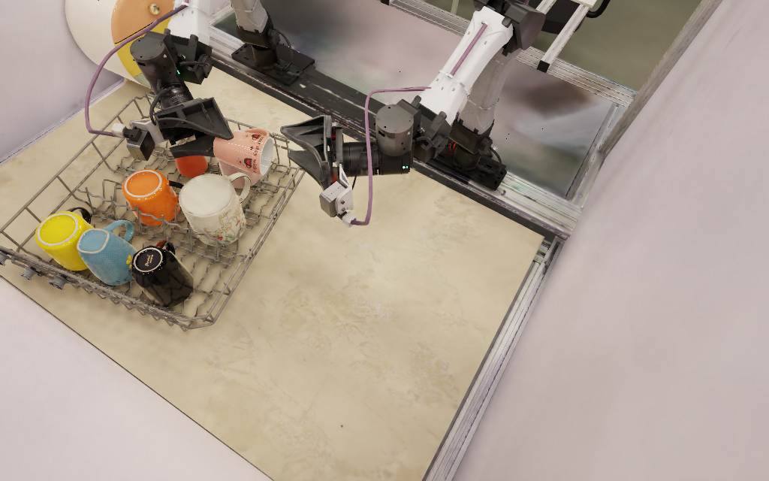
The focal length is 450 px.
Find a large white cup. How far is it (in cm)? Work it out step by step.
Location: (206, 214)
Endpoints: (178, 200), (242, 208)
Size in the image = √((242 − 178)² + (208 − 200)²) = 64 px
Physical size ≈ 11.8 cm
Depth = focal length × physical size ÷ size in the image = 450 × 11.8 ÷ 64 = 83.0 cm
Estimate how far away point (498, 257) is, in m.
0.980
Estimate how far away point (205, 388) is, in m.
0.792
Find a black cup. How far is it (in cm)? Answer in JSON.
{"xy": [158, 267], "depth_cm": 77.3}
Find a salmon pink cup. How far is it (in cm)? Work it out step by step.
Location: (239, 152)
Endpoints: (214, 140), (272, 154)
Size in the image = √((272 − 214)² + (154 − 140)²) = 60 px
Physical size ≈ 10.4 cm
Depth = focal length × physical size ÷ size in the image = 450 × 10.4 ÷ 60 = 78.0 cm
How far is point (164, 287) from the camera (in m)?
0.798
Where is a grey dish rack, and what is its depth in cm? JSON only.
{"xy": [37, 264], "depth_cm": 80.1}
